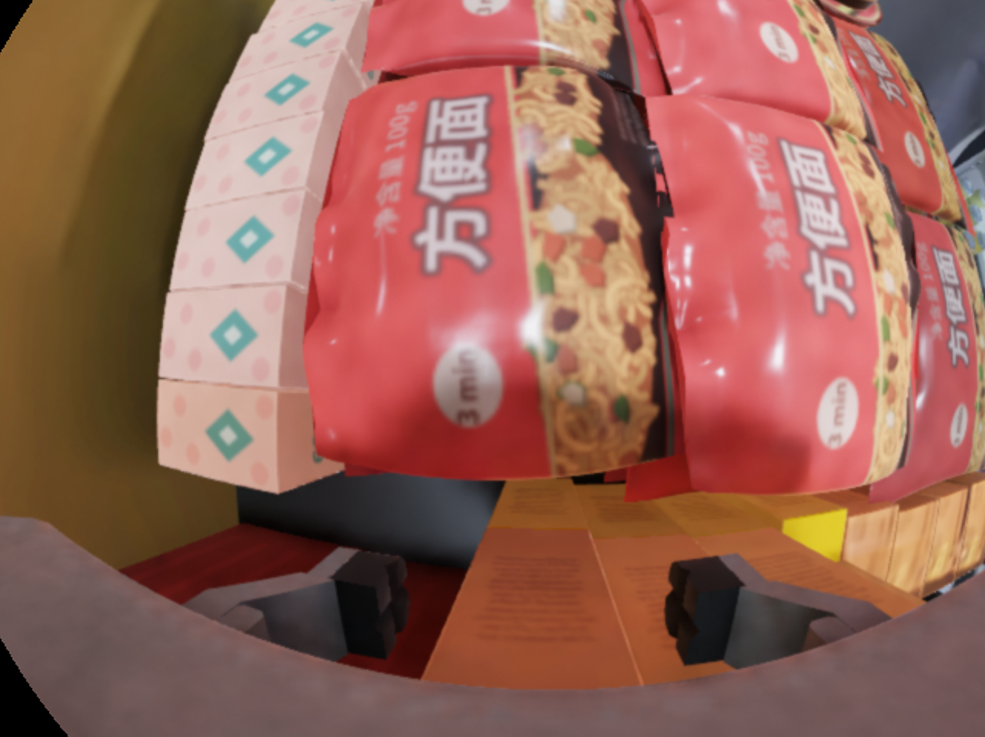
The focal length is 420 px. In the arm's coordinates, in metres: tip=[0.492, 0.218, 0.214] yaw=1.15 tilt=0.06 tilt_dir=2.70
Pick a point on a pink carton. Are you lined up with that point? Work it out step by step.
Pink carton: at (195, 327)
Spot straight below the gripper: (540, 458)
Offset right in the image ≈ -0.192 m
Offset up in the image ≈ 0.071 m
Image right, in the arm's axes = (cos(yaw), sin(yaw)) = (cos(1.15), sin(1.15)) = (0.408, 0.913)
Image up, in the arm's axes = (-sin(yaw), cos(yaw)) = (-0.913, 0.408)
Move = offset right × image right + offset up × image up = -0.192 × (0.408, 0.913) + 0.071 × (-0.913, 0.408) = (-0.143, -0.146) m
Target = tip + move = (0.492, 0.218) + (-0.143, -0.146) = (0.349, 0.072) m
Distance to move = √((-0.143)² + (-0.146)²) = 0.204 m
Lined up (within 0.02 m)? 0.204 ≥ 0.02, so no
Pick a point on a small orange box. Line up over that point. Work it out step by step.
Small orange box: at (978, 498)
Spot straight below the gripper: (540, 458)
Offset right in the image ≈ 0.299 m
Offset up in the image ≈ -0.038 m
Image right, in the arm's axes = (cos(yaw), sin(yaw)) = (cos(1.15), sin(1.15)) = (0.408, 0.913)
Image up, in the arm's axes = (-sin(yaw), cos(yaw)) = (-0.913, 0.408)
Move = offset right × image right + offset up × image up = 0.299 × (0.408, 0.913) + (-0.038) × (-0.913, 0.408) = (0.157, 0.257) m
Target = tip + move = (0.492, 0.218) + (0.157, 0.257) = (0.649, 0.475) m
Distance to move = √(0.157² + 0.257²) = 0.301 m
Lined up before the move (within 0.02 m)? 0.301 ≥ 0.02, so no
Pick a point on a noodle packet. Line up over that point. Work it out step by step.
Noodle packet: at (819, 286)
Spot straight below the gripper: (540, 458)
Offset right in the image ≈ 0.102 m
Offset up in the image ≈ 0.081 m
Image right, in the arm's axes = (cos(yaw), sin(yaw)) = (cos(1.15), sin(1.15)) = (0.408, 0.913)
Image up, in the arm's axes = (-sin(yaw), cos(yaw)) = (-0.913, 0.408)
Move = offset right × image right + offset up × image up = 0.102 × (0.408, 0.913) + 0.081 × (-0.913, 0.408) = (-0.032, 0.126) m
Target = tip + move = (0.492, 0.218) + (-0.032, 0.126) = (0.460, 0.344) m
Distance to move = √((-0.032)² + 0.126²) = 0.130 m
Lined up before the move (within 0.02 m)? 0.130 ≥ 0.02, so no
